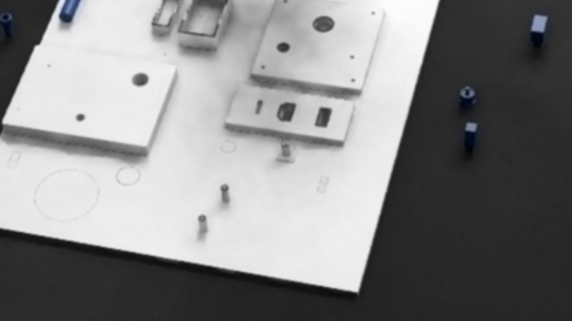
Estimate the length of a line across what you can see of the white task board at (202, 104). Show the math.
True size ≈ 38.1 cm
Endpoints: (23, 72), (401, 141)
Size in pixels = √((401 − 23)² + (141 − 72)²) = 384 px
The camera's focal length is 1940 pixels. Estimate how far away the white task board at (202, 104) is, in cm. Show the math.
Distance from the camera = focal length × true size / size in pixels = 1940 × 38.1 / 384 = 192.5 cm
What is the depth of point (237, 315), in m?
1.748
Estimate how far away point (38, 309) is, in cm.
178.4
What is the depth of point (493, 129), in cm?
184.5
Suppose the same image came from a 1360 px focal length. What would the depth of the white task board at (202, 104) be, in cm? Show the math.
Distance from the camera = focal length × true size / size in pixels = 1360 × 38.1 / 384 = 134.9 cm
